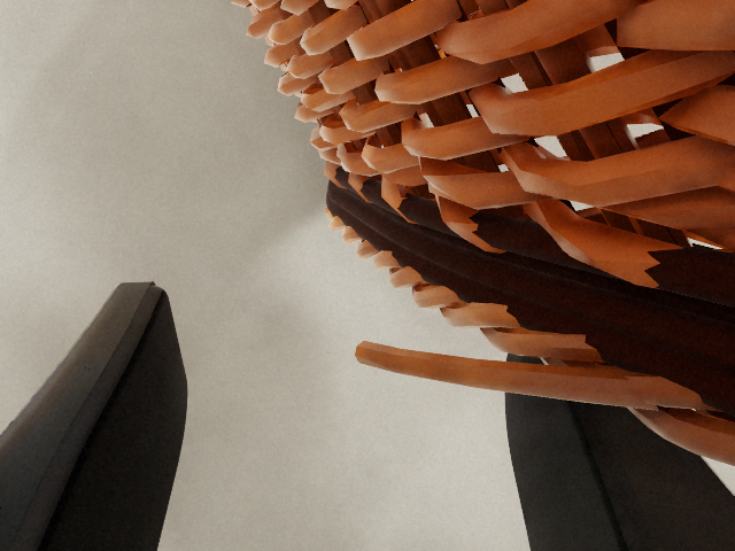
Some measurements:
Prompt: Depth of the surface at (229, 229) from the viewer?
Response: ~191 mm

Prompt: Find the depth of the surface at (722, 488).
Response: ~67 mm

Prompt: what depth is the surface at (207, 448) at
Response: ~179 mm

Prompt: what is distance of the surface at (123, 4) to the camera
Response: ~217 mm

